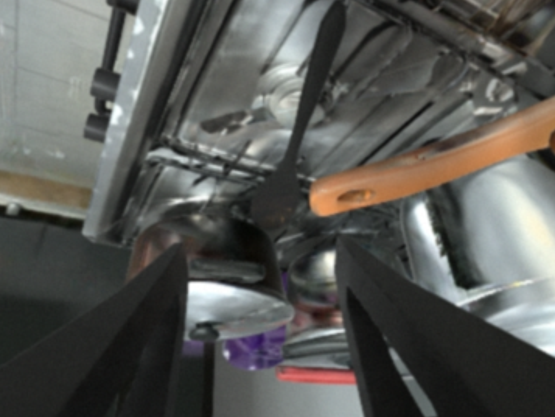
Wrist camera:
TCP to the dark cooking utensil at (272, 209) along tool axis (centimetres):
28.8
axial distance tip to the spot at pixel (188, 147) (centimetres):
30.7
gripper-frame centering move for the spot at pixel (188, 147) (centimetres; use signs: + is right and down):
(-7.3, +10.7)
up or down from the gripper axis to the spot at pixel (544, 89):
down
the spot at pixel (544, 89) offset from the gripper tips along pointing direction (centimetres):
27.7
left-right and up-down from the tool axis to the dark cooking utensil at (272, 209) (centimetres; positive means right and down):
(+2.2, +18.1)
